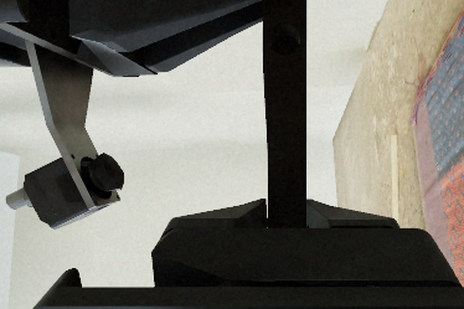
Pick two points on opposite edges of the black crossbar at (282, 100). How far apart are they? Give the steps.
Real span: about 1.7 cm
Edge pixels: (264, 100), (306, 100)
Span in the image = 306 - 264 = 42 px
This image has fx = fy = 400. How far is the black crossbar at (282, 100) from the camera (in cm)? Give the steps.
Distance from the camera = focal length * real span / span in the image = 400 * 1.7 / 42 = 16.2 cm
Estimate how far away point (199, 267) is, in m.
0.093
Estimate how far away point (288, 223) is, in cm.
17.0
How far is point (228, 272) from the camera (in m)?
0.093
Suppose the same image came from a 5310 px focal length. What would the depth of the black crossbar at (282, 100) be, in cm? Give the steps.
Distance from the camera = focal length * real span / span in the image = 5310 * 1.7 / 42 = 214.9 cm
